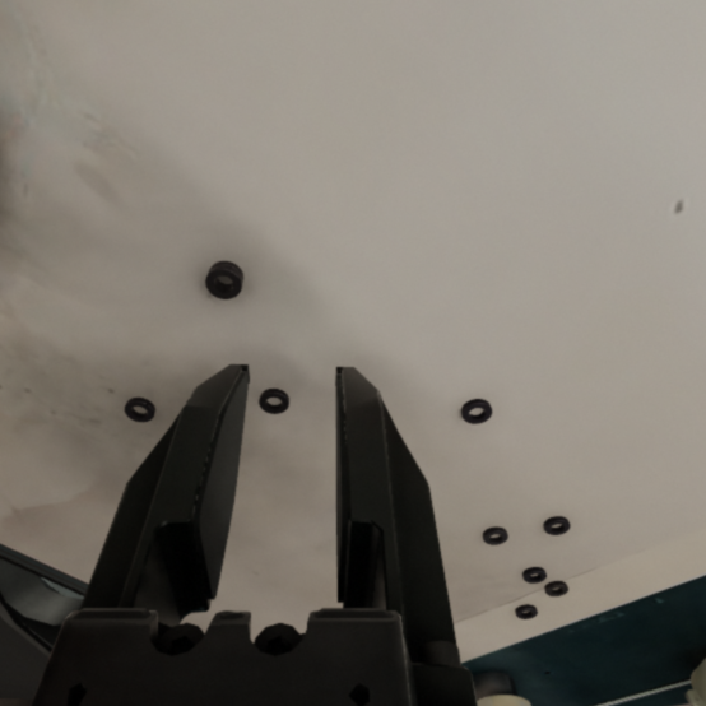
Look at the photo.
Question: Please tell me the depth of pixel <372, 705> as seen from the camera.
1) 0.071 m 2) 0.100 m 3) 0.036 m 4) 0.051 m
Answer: 4

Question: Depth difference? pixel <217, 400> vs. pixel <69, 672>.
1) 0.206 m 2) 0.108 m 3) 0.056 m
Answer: 3

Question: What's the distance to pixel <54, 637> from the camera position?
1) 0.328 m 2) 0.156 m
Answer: 1

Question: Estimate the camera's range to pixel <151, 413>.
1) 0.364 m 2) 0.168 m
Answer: 2

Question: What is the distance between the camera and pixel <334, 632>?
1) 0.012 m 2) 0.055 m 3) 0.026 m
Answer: 2

